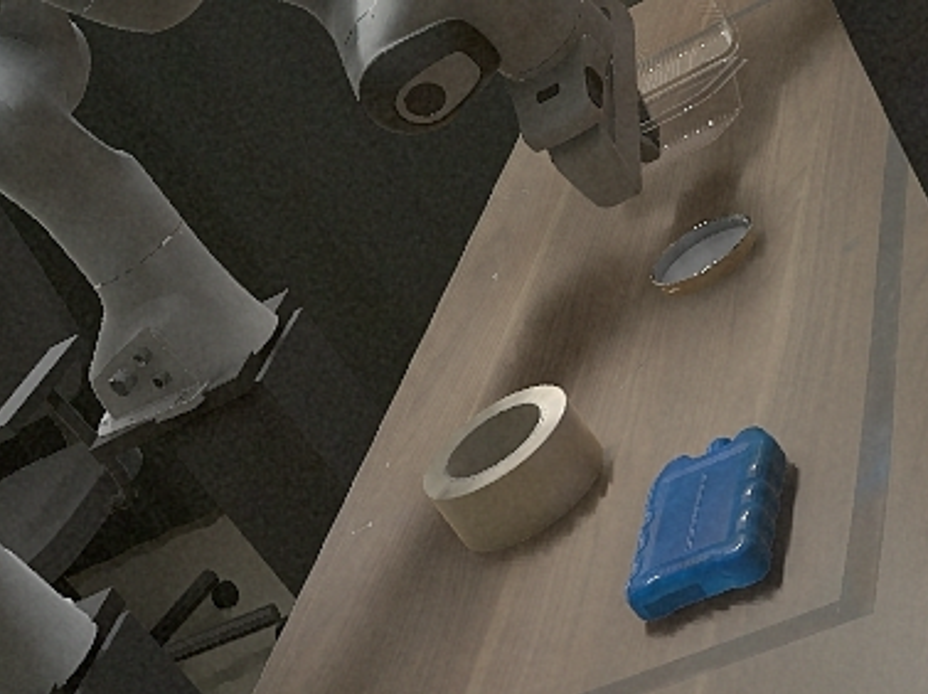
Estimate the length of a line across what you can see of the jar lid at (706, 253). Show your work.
Actual span: about 8.2 cm
Endpoints: (659, 285), (750, 225)
Span in the image = sqrt((750 - 659)^2 + (285 - 225)^2) = 109 px
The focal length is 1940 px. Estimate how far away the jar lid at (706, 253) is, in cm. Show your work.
Distance = focal length * actual span / span in the image = 1940 * 8.2 / 109 = 145.9 cm
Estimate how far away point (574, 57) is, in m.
1.47
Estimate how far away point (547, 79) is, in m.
1.48
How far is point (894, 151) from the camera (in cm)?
143.2
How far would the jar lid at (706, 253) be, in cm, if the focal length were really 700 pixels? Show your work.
Distance = focal length * actual span / span in the image = 700 * 8.2 / 109 = 52.7 cm
